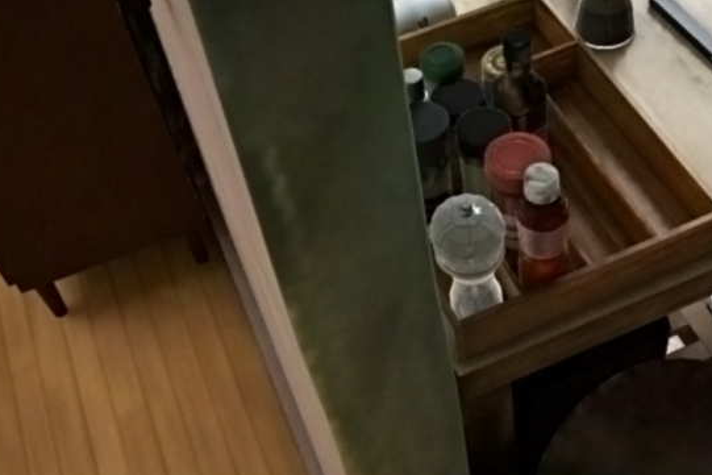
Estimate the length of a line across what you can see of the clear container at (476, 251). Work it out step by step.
True span: about 5.7 cm
Edge pixels: (438, 264), (503, 242)
Apparent span = sqrt((503 - 438)^2 + (264 - 242)^2) = 69 px
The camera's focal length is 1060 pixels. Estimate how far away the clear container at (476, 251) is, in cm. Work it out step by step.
Depth = focal length * true span / apparent span = 1060 * 5.7 / 69 = 87.6 cm
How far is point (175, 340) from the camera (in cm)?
206.2
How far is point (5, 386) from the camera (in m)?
2.021
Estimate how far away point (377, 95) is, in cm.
61.3
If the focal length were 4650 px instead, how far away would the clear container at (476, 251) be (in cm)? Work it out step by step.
Depth = focal length * true span / apparent span = 4650 * 5.7 / 69 = 384.1 cm
